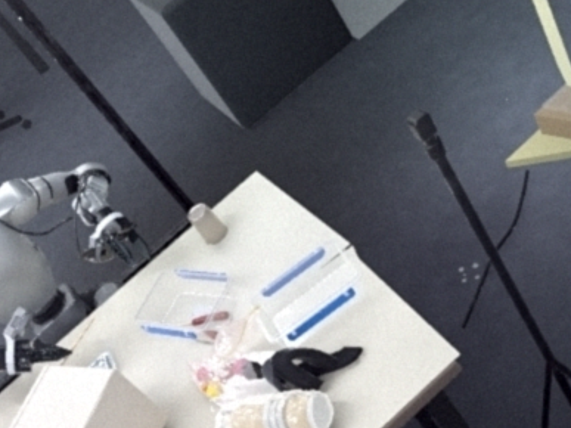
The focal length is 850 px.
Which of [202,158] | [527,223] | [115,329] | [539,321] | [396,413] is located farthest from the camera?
[202,158]

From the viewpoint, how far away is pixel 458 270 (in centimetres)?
250.0

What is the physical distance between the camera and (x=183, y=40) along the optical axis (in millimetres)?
3268

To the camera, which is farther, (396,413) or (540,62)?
(540,62)

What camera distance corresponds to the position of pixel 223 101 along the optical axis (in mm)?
3472

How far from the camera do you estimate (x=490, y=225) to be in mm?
2554

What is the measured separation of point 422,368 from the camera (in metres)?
1.372

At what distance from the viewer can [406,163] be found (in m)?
2.934

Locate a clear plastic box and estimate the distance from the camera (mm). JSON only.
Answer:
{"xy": [300, 295], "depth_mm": 1618}

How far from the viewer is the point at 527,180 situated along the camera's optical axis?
2.587 metres

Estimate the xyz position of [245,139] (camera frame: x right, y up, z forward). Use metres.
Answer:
(-0.165, 0.309, 3.540)

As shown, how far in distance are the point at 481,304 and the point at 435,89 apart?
3.399ft

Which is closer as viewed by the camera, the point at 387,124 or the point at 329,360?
the point at 329,360

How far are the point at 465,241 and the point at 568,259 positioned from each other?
0.334m

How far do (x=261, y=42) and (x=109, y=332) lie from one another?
1858 mm

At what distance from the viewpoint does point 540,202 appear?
2512 millimetres

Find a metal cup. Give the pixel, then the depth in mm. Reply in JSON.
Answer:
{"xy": [210, 229], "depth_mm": 1836}

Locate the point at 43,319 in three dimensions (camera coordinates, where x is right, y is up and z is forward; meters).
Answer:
(-0.571, -0.249, 2.051)

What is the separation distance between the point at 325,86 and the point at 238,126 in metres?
0.417
